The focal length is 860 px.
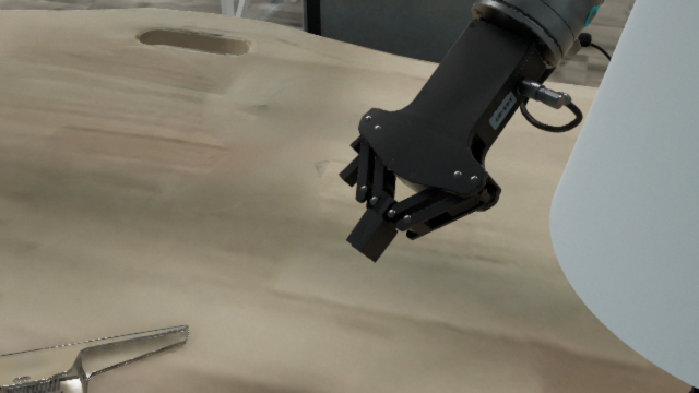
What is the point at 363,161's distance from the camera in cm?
47.3

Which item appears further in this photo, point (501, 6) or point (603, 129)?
point (501, 6)

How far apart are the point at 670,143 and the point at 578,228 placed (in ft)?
0.177

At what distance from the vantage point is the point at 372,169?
483 mm

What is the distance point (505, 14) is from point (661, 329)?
23.2 centimetres

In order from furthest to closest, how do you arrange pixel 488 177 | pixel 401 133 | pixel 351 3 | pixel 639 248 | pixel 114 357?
pixel 351 3 → pixel 114 357 → pixel 401 133 → pixel 488 177 → pixel 639 248

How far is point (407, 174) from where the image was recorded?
0.449 meters

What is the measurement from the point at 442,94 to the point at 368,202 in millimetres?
72

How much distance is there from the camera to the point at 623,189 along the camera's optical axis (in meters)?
0.256

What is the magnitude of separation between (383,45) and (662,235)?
2.342ft

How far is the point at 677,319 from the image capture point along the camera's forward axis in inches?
9.76

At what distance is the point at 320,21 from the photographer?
935mm

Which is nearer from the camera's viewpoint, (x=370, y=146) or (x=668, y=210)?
(x=668, y=210)

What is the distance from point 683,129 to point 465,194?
0.202 m

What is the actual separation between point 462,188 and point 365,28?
1.738 ft

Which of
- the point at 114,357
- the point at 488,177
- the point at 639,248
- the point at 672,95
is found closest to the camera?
the point at 672,95

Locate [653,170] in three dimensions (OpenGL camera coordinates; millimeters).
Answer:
(86, 7, -243)

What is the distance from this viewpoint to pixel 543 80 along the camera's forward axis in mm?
505

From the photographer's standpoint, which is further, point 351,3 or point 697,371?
point 351,3

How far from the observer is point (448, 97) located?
0.456 m

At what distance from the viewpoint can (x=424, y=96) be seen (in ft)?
1.523

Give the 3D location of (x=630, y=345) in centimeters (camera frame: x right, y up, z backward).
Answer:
(8.7, -4.6, -26.4)

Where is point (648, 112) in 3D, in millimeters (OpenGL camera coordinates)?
(85, 24, -243)
